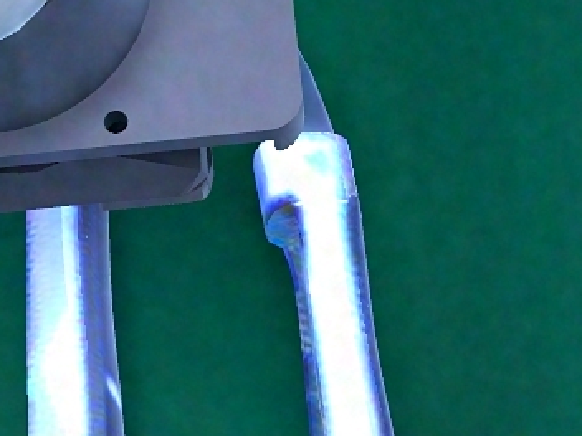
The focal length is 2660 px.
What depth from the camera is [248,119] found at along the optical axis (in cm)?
43.6

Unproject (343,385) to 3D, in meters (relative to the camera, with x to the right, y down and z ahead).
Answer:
(0.011, 0.034, 0.547)

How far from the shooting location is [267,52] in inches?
17.31

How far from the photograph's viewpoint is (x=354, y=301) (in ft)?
1.829

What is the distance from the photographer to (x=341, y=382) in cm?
54.8

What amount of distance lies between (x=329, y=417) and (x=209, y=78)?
0.125 metres

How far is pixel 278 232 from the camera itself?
22.74 inches

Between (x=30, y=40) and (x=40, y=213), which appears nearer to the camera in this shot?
(x=30, y=40)

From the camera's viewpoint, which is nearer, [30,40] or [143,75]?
[30,40]

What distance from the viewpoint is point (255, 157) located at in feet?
1.910

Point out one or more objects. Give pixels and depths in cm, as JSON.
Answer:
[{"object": "pen housing", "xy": [336, 337], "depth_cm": 55.3}]

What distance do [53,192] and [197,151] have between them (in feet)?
0.086

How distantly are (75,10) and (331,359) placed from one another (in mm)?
163

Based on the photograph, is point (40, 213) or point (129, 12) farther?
point (40, 213)

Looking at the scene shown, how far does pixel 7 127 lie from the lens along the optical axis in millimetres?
436

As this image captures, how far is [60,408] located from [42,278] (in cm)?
2.8

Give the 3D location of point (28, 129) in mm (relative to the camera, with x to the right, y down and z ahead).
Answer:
(-43, -15, 437)

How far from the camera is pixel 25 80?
0.417 metres
